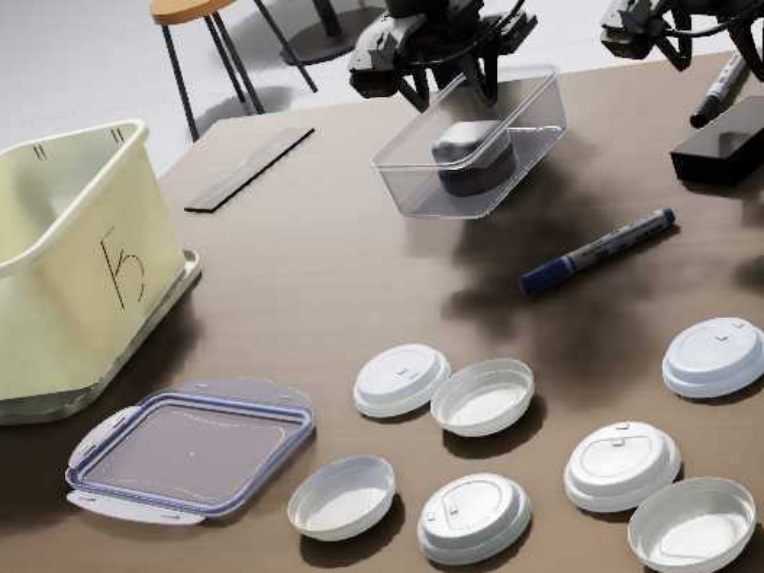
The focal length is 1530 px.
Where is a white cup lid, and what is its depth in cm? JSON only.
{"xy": [598, 462], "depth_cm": 103.9}
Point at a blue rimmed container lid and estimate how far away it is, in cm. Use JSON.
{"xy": [237, 448], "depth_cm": 123.6}
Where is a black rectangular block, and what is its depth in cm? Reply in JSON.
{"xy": [729, 134], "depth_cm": 135.6}
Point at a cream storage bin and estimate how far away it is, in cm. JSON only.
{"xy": [74, 209], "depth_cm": 136.8}
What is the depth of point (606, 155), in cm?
146.9
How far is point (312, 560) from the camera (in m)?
1.080
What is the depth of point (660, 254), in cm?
128.0
